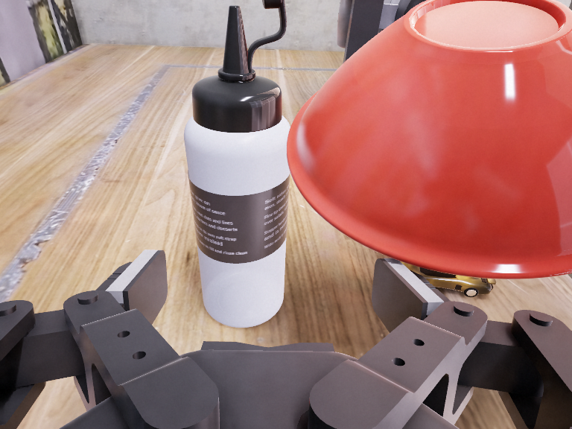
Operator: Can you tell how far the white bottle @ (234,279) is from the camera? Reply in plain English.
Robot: From the lens, the white bottle @ (234,279) is about 9.3 inches away.
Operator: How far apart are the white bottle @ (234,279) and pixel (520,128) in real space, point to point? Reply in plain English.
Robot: A straight line from the white bottle @ (234,279) to pixel (520,128) would be 6.8 inches long.
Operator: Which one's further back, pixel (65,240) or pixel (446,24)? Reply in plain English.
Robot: Of the pair pixel (65,240) and pixel (446,24), the one farther out is pixel (65,240).
